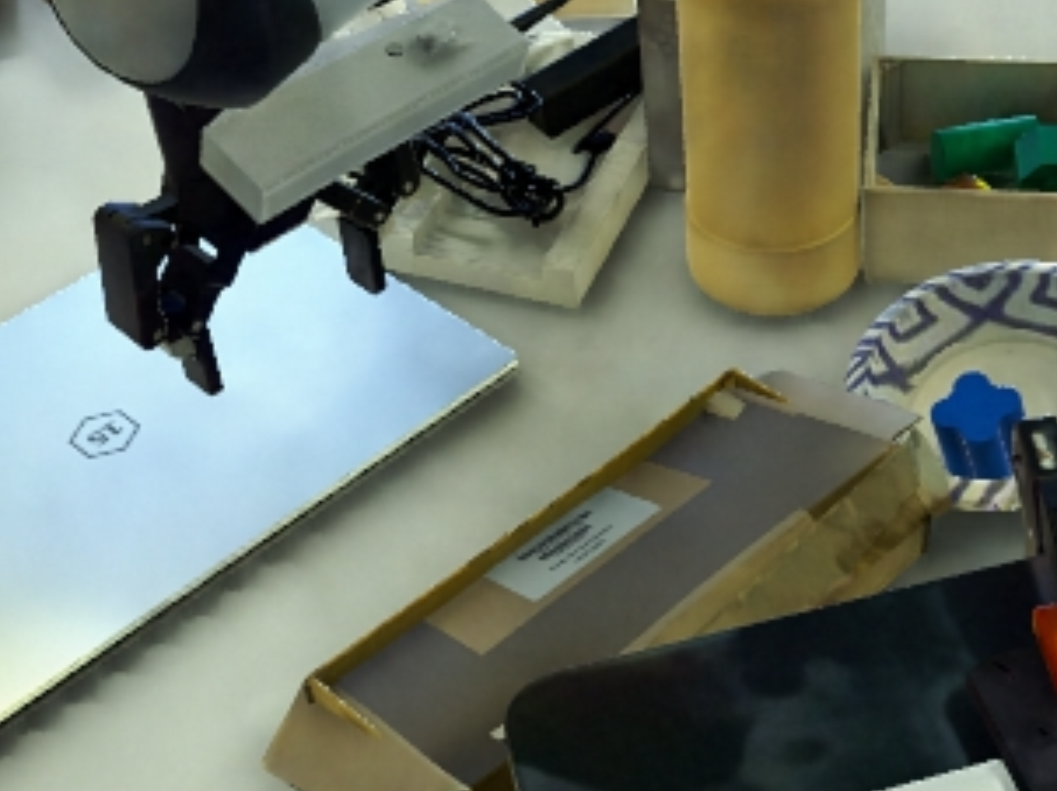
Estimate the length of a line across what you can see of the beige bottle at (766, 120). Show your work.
Physical size ≈ 8.9 cm
Edge pixels: (683, 120), (860, 120)
Apparent size = 860 - 683 = 177 px
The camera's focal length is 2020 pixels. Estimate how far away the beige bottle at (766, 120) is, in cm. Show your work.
Depth = focal length · physical size / apparent size = 2020 · 8.9 / 177 = 101.6 cm
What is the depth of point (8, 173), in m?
1.185
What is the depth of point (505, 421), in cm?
100.6
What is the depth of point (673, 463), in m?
0.930
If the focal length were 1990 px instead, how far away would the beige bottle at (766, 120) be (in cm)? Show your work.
Depth = focal length · physical size / apparent size = 1990 · 8.9 / 177 = 100.1 cm
